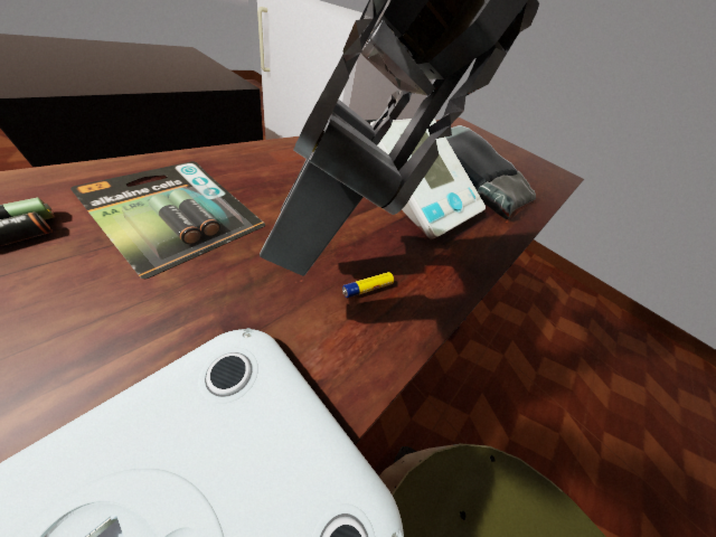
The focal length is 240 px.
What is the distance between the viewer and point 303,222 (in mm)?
97

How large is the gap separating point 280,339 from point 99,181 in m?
0.205

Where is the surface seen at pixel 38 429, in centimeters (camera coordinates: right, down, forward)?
(-13.9, 7.0, 10.3)

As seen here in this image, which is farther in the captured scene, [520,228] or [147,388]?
[520,228]

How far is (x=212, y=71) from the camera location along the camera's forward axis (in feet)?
2.654

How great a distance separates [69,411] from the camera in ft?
0.357

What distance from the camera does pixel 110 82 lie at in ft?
1.967

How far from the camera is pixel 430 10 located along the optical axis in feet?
0.206

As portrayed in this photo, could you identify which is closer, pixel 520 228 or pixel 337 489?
pixel 337 489

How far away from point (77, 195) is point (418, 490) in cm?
65.2

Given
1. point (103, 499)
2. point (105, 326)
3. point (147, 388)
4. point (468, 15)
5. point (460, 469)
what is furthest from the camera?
point (460, 469)

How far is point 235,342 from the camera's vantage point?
5.08 inches

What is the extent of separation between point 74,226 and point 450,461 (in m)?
0.678

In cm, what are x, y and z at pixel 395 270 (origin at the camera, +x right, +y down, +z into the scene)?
(3.4, 0.2, 21.3)

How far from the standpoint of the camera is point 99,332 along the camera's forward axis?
131mm

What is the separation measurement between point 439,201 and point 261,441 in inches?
9.79

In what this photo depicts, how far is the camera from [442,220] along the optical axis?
0.251m

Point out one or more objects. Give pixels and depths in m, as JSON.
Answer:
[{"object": "yellow battery", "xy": [368, 284], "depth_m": 0.183}]
